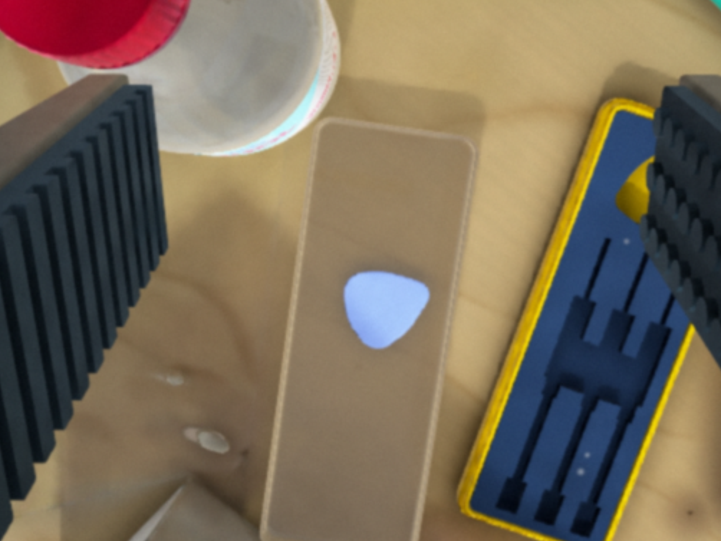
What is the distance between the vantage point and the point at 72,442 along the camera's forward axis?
1.183ft

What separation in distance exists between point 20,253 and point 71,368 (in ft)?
0.047

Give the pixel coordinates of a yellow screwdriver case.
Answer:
(487,428)

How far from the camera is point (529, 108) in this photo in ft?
1.092

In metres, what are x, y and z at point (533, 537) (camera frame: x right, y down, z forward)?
(0.067, 0.103, 0.350)

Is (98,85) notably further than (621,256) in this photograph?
No

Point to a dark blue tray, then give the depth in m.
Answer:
[619, 356], 0.339 m

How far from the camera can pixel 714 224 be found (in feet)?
0.261

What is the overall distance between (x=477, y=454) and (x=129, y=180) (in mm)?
277

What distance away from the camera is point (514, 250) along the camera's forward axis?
34.2cm

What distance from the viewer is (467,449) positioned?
35.5 cm

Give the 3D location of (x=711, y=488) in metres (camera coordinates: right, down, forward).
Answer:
(0.138, 0.086, 0.354)

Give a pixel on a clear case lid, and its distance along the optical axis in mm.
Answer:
(343, 442), 354 mm

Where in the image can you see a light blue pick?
(397,303)

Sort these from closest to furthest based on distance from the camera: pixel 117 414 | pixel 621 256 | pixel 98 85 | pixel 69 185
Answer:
pixel 69 185 → pixel 98 85 → pixel 621 256 → pixel 117 414

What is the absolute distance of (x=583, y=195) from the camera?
1.065 feet

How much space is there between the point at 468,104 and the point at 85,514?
222mm

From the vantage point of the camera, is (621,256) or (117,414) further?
(117,414)

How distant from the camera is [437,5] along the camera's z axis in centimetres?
32.8

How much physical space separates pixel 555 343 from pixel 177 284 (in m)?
0.145

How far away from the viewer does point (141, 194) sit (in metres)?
0.094
